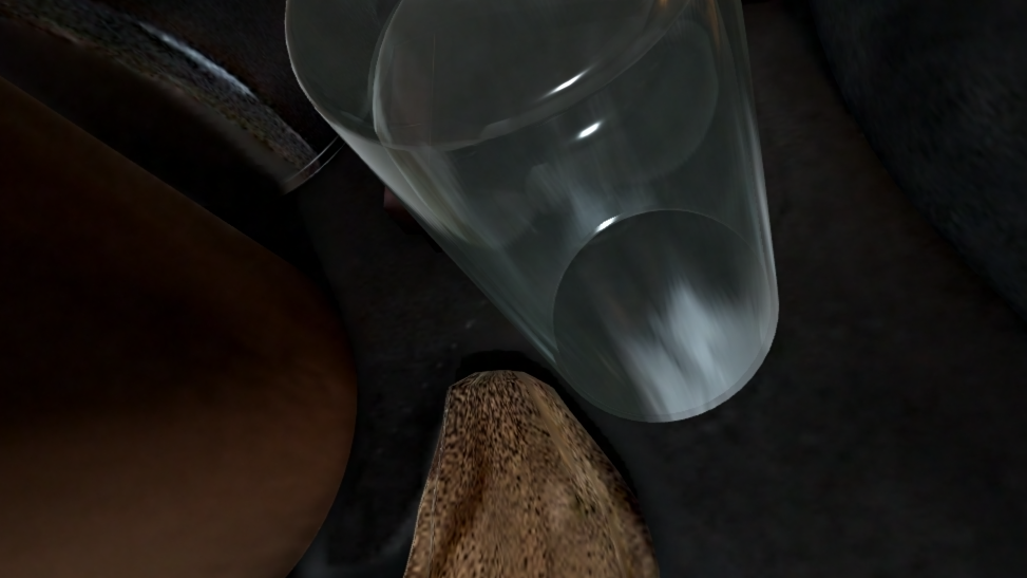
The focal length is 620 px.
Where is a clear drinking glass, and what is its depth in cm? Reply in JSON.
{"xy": [617, 114], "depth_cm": 6.0}
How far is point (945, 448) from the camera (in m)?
0.136
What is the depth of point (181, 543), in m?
0.134
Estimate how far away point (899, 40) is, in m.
0.134
